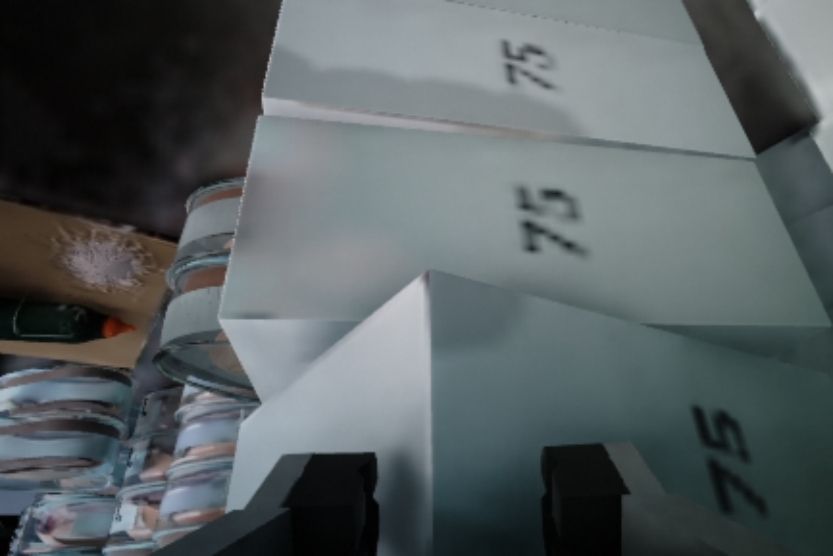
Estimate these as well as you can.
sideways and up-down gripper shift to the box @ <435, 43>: left: 9 mm, up: 103 mm
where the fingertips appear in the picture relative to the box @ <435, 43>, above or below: below
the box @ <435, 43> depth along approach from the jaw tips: 100 mm
